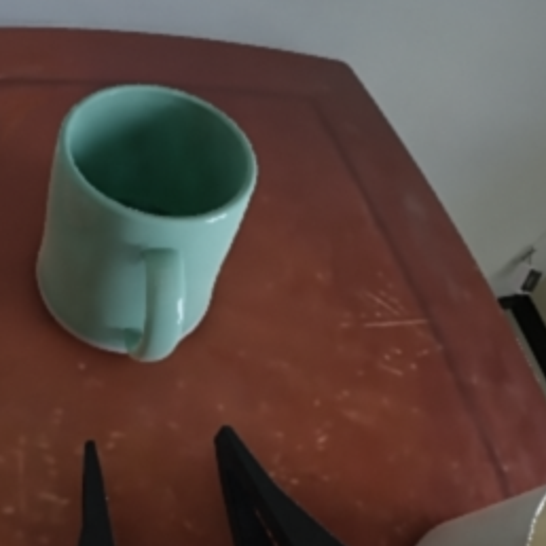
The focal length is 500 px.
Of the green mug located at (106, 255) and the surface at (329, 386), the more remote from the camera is the surface at (329, 386).
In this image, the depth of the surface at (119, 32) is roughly 400 millimetres.
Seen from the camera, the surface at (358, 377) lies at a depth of 291 millimetres.
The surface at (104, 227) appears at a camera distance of 175 millimetres.
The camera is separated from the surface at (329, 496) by 241 millimetres.
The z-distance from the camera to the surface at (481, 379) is 329 millimetres.
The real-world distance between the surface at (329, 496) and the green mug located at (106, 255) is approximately 164 millimetres.
